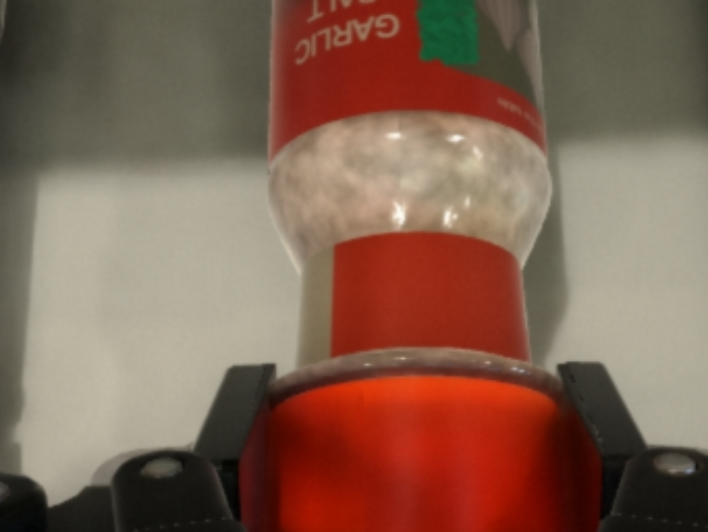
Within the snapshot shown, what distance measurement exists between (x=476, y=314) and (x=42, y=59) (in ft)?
0.412

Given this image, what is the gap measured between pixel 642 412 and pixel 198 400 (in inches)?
3.33

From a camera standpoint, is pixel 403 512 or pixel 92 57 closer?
pixel 403 512

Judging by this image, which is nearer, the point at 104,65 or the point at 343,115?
the point at 343,115

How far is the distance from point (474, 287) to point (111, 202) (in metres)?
0.098

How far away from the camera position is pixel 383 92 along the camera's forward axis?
0.168 meters

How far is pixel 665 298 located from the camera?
226 mm

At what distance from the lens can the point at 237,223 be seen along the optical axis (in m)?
0.234

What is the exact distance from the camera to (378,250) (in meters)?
0.165

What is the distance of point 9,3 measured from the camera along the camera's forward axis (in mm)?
248

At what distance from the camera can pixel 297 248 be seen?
0.581 feet

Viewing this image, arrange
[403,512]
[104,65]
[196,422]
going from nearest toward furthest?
1. [403,512]
2. [196,422]
3. [104,65]

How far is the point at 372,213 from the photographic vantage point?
0.166 m

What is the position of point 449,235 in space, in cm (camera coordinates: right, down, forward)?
(1.4, -0.4, 16.6)

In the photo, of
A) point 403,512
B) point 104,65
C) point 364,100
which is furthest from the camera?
point 104,65

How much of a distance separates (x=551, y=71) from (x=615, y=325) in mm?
54

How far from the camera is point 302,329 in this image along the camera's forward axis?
17.1 cm

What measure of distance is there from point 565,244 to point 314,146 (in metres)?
0.078

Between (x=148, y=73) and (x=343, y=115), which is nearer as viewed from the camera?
(x=343, y=115)

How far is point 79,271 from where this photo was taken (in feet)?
0.762

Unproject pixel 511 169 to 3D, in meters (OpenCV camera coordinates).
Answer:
(0.023, -0.014, 0.170)

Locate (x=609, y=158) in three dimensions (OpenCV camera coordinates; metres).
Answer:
(0.051, -0.022, 0.234)

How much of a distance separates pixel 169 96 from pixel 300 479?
111 millimetres
